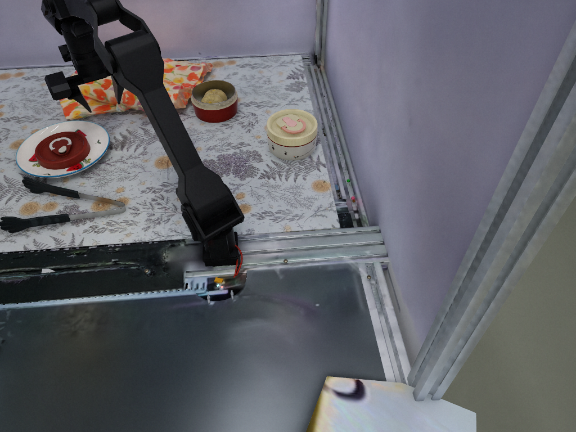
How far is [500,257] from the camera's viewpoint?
0.398 m

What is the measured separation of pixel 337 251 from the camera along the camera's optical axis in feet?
2.794

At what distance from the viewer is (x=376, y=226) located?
893 mm

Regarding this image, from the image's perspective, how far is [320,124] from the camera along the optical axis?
1.147 m

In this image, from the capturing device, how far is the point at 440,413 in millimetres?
646

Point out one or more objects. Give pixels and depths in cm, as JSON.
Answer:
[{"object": "red lunch box", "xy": [211, 116], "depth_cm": 111.4}, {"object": "cream lid", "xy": [288, 129], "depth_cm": 100.9}, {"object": "white lunch box", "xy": [289, 153], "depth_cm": 101.3}, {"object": "white plate", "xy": [95, 132], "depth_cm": 108.8}]

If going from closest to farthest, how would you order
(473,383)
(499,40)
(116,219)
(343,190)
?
(499,40), (116,219), (343,190), (473,383)

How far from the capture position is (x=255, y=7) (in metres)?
1.292

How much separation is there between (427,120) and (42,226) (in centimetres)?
75.9

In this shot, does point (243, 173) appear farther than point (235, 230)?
Yes

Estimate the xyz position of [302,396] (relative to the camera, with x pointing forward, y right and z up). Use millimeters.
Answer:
(664, 21, -268)

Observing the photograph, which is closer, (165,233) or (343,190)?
(165,233)

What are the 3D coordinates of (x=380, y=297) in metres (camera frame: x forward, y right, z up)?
(0.796, 0.165, -0.146)

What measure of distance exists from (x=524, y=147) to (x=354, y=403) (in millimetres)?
448

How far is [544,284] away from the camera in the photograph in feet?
5.587

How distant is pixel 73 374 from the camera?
0.688 m

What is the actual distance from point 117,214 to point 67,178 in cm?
17.7

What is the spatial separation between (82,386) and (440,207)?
0.583m
